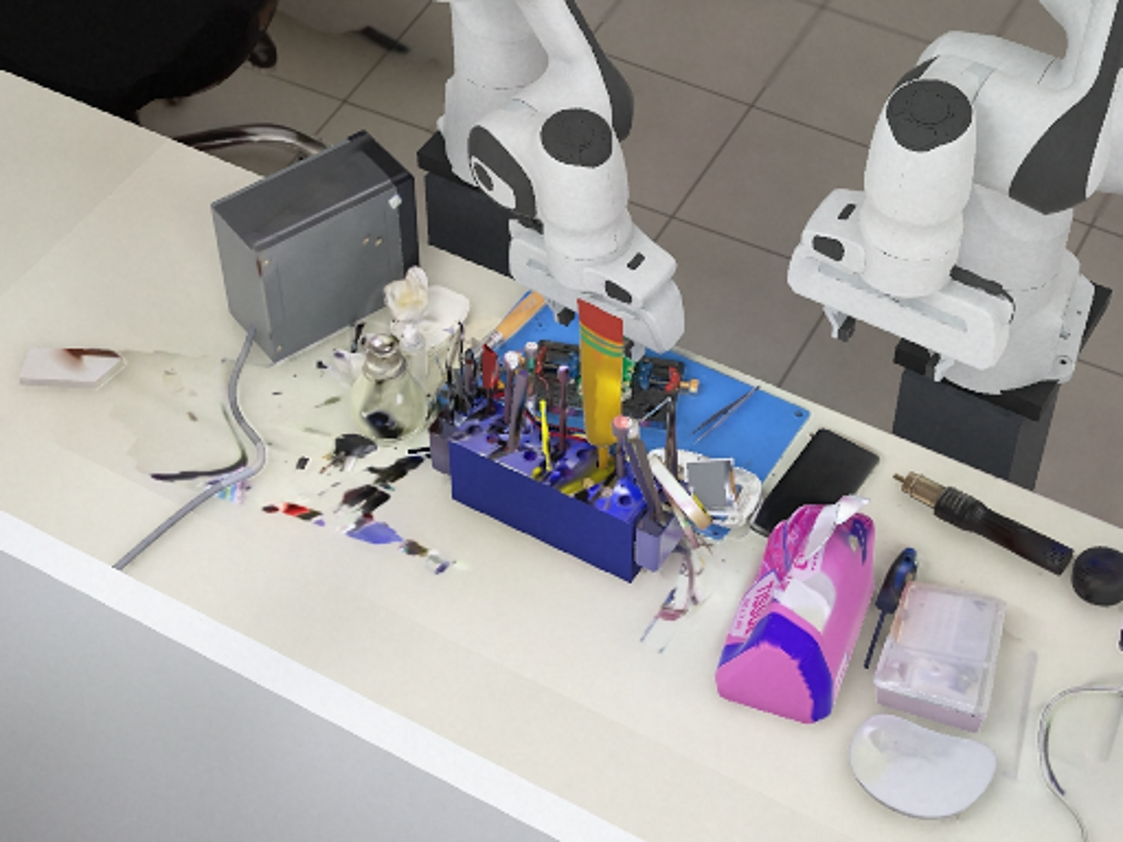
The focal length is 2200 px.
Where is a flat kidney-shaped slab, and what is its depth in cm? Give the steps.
Position in the image: (922, 775)
Edge pixels: (848, 750), (983, 791)
Size in pixels = √((983 - 848)² + (791 - 750)²) = 141 px
Actual size ≈ 12.7 cm
Depth = focal length × actual size / size in pixels = 2200 × 12.7 / 141 = 198.2 cm
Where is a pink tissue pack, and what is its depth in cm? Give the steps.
Position in the image: (781, 632)
Edge pixels: (765, 712), (838, 502)
Size in pixels = √((838 - 765)² + (712 - 502)²) = 222 px
Actual size ≈ 21.2 cm
Depth = focal length × actual size / size in pixels = 2200 × 21.2 / 222 = 210.1 cm
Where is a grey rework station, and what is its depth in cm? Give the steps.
Position in the image: (334, 264)
Edge pixels: (226, 292), (416, 196)
Size in pixels = √((416 - 226)² + (292 - 196)²) = 213 px
Actual size ≈ 23.4 cm
Depth = focal length × actual size / size in pixels = 2200 × 23.4 / 213 = 241.7 cm
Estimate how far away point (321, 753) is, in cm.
164.0
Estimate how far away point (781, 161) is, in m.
3.788
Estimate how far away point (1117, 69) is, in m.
1.830
